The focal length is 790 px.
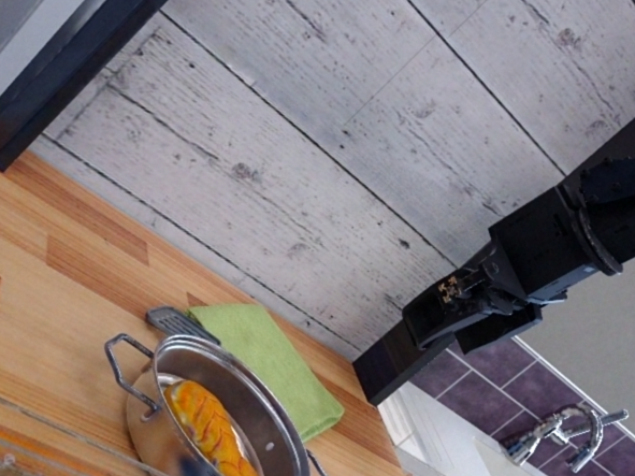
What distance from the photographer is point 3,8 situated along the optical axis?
1.17m

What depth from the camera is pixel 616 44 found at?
55.2 centimetres

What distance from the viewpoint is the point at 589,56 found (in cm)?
55.2

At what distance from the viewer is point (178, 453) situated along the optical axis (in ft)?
1.11

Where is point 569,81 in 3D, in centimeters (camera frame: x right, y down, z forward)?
(17.6, -10.9, 55.9)

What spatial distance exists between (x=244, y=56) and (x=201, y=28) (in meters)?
0.03

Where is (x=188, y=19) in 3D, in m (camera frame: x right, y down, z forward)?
(-0.077, -0.130, 0.470)

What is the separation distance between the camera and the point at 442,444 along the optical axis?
689 mm

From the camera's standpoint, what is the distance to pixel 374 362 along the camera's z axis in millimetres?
642

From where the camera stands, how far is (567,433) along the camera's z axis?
0.82 meters

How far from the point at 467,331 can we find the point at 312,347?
162 millimetres

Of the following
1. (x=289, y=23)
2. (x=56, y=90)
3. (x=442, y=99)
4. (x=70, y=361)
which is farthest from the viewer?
(x=442, y=99)

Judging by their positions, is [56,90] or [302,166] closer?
[56,90]

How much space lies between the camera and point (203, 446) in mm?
373

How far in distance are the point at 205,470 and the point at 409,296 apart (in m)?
0.33

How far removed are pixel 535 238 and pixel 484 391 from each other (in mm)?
380

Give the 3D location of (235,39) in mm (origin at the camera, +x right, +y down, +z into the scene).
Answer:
(-50, -121, 484)

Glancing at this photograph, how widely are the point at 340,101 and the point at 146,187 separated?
0.14 m

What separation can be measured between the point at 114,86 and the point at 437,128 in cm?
22.1

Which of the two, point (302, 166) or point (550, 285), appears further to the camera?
point (302, 166)

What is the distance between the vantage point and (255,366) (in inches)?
19.46

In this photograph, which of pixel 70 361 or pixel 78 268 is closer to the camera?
pixel 70 361

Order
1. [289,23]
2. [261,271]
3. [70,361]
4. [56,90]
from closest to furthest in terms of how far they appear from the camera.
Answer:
[70,361] → [56,90] → [289,23] → [261,271]
